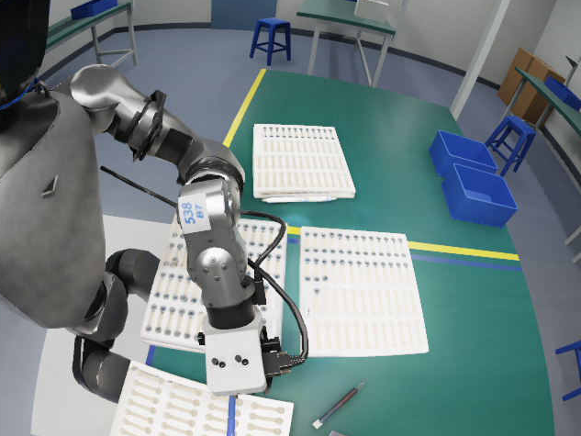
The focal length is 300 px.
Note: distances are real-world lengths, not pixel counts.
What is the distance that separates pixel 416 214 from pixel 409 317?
253 millimetres

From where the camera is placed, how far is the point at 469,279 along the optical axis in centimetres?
51.8

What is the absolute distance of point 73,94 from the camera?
251mm

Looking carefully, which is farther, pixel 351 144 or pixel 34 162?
pixel 351 144

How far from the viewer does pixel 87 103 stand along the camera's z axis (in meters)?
0.26

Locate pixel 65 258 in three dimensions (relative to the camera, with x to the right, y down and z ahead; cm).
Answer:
(-24.0, 4.1, 25.1)

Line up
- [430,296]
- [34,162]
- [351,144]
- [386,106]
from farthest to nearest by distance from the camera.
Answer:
[386,106] → [351,144] → [430,296] → [34,162]

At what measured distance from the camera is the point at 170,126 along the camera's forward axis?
33.4 cm

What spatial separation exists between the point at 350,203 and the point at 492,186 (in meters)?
0.42

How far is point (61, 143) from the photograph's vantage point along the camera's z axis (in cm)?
22.2

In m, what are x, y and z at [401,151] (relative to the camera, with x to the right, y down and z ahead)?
(0.304, -0.184, 0.764)

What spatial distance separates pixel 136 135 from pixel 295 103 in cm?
63.5

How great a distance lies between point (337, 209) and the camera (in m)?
0.60

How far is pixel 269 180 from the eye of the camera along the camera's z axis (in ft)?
2.00

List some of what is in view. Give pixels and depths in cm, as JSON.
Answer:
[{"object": "white slotted tray", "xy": [186, 289], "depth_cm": 44.7}]

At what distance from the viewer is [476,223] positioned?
0.62m

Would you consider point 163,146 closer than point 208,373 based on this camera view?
No

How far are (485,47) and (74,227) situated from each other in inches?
46.64
